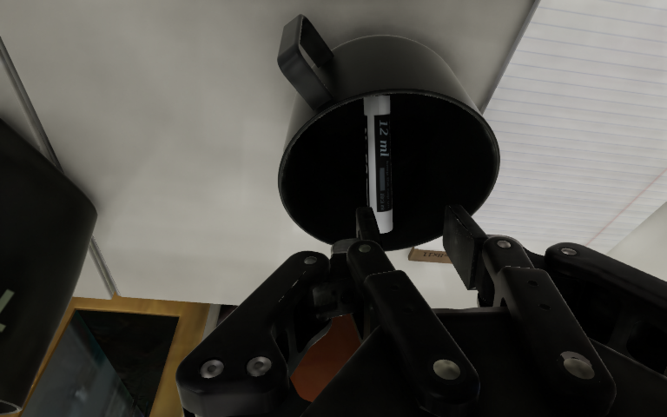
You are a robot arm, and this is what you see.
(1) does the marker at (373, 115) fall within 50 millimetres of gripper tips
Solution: No
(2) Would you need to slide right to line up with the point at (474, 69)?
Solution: Yes
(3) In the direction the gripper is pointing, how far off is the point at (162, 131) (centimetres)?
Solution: Approximately 13.0 centimetres.
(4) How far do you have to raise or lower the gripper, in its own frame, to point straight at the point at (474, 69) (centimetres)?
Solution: Move the gripper 6.6 centimetres up.
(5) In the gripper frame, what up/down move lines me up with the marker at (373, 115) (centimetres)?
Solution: Go 3.8 centimetres up.
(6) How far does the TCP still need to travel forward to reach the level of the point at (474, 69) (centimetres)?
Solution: Around 11.5 centimetres to go.
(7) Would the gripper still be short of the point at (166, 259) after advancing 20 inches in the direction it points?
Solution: No
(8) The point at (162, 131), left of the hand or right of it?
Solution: Left, I think.
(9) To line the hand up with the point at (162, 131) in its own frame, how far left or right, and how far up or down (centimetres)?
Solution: You'd move 16.9 centimetres left and 1.9 centimetres up.
